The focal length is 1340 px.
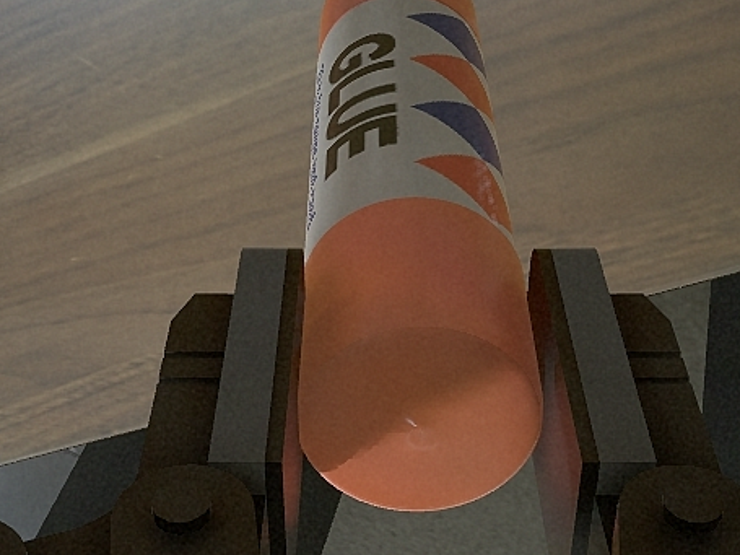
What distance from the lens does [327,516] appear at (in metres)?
1.02

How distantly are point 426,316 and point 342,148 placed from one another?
0.04 m

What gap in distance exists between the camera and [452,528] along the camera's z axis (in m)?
1.84

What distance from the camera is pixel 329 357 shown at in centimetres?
13.8

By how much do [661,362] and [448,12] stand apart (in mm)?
86

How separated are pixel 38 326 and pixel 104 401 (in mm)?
39

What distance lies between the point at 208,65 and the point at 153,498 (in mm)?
293

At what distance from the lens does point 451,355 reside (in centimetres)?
13.7

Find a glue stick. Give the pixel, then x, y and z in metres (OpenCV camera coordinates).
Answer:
(400, 7), at (0.005, -0.041, 0.201)

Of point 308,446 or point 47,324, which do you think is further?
point 47,324

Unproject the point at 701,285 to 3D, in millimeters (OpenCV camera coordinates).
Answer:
(367, 9, 1481)

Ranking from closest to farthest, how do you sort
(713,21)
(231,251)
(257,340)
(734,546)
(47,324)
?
(734,546) < (257,340) < (713,21) < (231,251) < (47,324)

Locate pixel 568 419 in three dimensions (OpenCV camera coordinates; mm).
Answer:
(19, 13, 126)

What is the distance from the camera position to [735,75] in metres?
0.35

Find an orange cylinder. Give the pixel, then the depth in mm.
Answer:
(436,386), 139 mm

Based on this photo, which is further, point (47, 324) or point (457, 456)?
point (47, 324)

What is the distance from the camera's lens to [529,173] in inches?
15.32

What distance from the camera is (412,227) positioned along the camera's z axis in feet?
0.49

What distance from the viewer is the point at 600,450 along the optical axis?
0.12 meters
